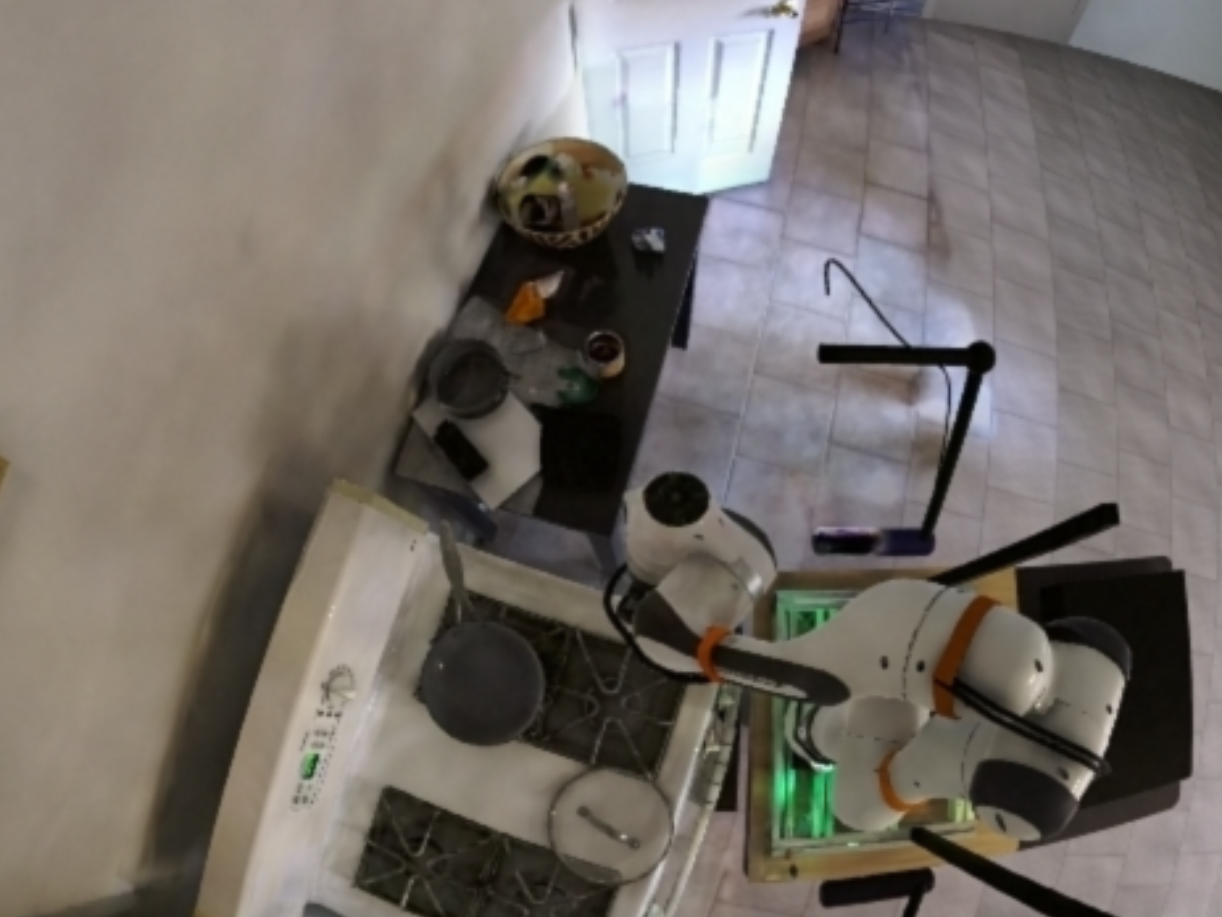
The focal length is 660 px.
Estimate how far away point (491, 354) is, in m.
1.443
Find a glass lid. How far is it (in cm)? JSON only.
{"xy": [636, 833], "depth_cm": 90.5}
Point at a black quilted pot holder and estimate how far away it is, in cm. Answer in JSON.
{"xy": [585, 438], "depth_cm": 138.9}
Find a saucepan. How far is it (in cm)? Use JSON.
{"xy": [467, 367], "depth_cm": 145.9}
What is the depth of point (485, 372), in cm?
145.2
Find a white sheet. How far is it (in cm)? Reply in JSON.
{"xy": [517, 436], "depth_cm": 139.4}
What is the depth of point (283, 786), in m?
0.752
